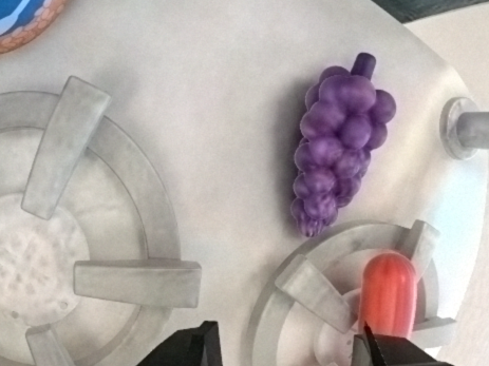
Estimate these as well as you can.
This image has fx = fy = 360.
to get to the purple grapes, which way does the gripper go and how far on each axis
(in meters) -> Head 0.019 m to the right, 0.067 m up and 0.050 m forward.
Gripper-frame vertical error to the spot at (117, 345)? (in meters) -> Shift 0.020 m down to line up.
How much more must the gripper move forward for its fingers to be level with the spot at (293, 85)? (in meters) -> 0.077 m forward.
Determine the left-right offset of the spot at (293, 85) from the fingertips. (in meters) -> 0.001 m to the right.
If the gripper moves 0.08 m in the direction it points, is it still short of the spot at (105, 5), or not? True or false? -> false
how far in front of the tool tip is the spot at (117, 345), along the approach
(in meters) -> I'd say 0.027 m.
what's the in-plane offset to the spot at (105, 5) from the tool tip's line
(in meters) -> The offset is 0.074 m to the left and 0.119 m up.
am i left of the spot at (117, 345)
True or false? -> false
